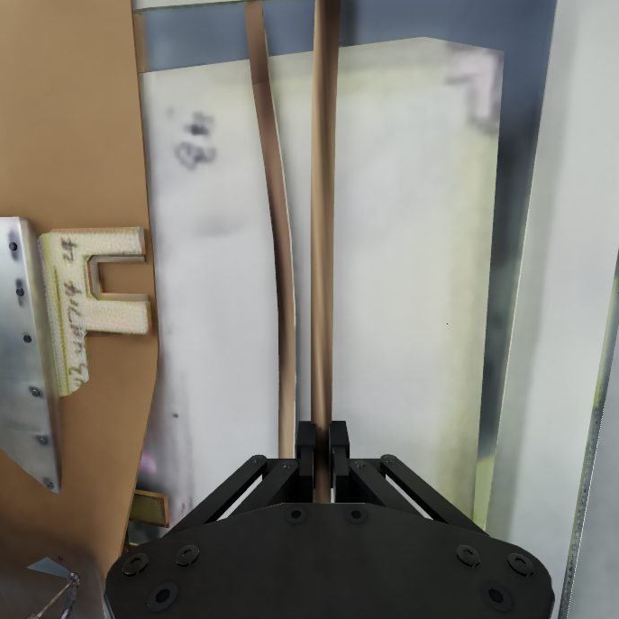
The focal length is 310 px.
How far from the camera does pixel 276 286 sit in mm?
161

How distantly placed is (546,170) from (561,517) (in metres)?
0.159

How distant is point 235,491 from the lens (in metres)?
0.091

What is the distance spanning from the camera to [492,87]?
0.127 metres

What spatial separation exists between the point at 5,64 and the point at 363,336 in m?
0.228

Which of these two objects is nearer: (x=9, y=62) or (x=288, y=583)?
(x=288, y=583)

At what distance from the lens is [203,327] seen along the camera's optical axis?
175 mm

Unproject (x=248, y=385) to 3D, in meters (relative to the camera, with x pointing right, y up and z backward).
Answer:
(-0.033, -0.042, -0.174)

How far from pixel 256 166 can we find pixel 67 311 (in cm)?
13.8

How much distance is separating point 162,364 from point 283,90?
15.6 centimetres

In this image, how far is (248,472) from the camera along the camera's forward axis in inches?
3.89

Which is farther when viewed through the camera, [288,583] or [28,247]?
[28,247]

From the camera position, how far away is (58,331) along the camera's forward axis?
189mm

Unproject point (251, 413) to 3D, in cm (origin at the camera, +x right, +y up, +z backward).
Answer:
(-3.2, -5.8, -17.6)

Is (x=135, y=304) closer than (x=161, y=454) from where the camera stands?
Yes

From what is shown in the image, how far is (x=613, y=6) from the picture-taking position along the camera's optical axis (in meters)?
0.114

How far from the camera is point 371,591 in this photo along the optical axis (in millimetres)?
60
